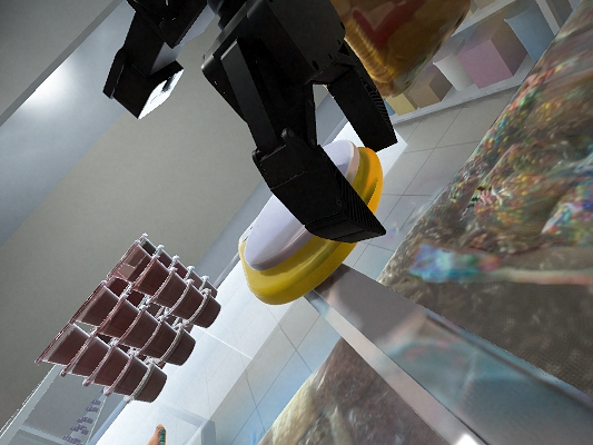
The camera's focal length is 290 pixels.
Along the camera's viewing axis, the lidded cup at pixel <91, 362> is 0.283 metres out.
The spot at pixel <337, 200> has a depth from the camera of 0.150 metres.
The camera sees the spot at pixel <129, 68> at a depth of 0.193 metres.
